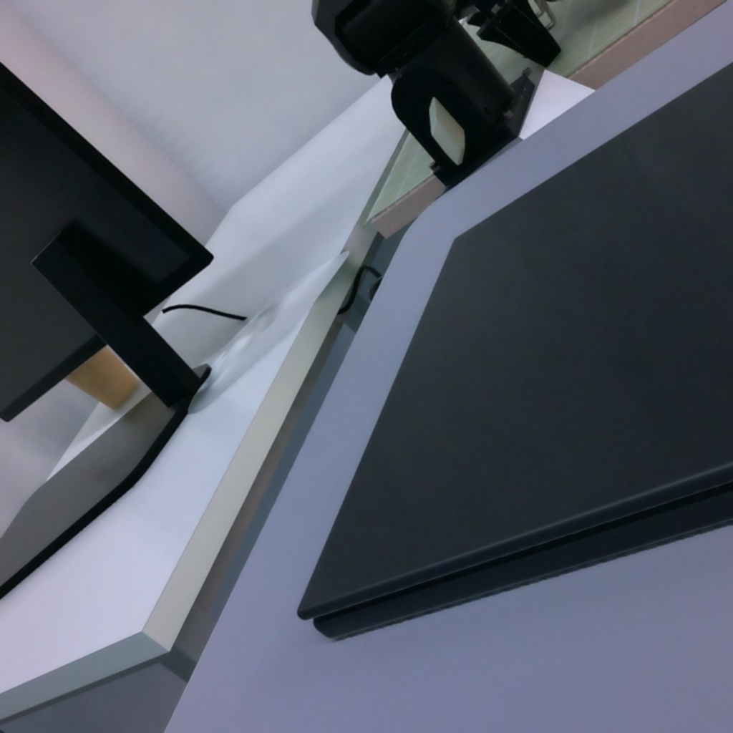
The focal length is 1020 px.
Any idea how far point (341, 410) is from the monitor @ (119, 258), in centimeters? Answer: 56.0
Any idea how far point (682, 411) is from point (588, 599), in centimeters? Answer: 5.8
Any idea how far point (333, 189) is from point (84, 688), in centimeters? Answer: 67.1
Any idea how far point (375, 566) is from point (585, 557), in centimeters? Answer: 8.2
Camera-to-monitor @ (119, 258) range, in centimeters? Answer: 101.6
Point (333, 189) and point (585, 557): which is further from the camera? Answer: point (333, 189)
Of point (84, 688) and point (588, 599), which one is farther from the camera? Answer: point (84, 688)
